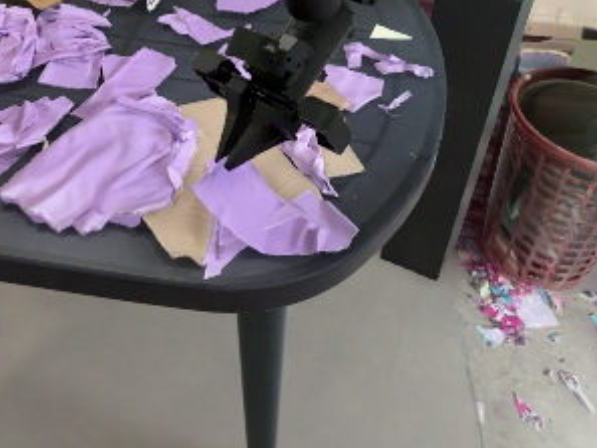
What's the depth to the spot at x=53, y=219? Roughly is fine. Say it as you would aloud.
seventy-six centimetres
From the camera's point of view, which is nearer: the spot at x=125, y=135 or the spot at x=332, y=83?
the spot at x=125, y=135
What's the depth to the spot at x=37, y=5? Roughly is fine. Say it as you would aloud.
one hundred five centimetres
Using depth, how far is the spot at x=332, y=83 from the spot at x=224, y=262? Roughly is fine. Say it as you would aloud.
thirty-five centimetres
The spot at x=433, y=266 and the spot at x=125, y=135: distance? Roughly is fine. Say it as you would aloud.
ninety-five centimetres
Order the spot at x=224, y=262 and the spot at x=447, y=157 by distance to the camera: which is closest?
the spot at x=224, y=262
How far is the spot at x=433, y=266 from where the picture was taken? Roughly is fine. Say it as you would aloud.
one hundred sixty-four centimetres
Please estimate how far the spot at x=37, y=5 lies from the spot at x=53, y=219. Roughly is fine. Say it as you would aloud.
forty-four centimetres
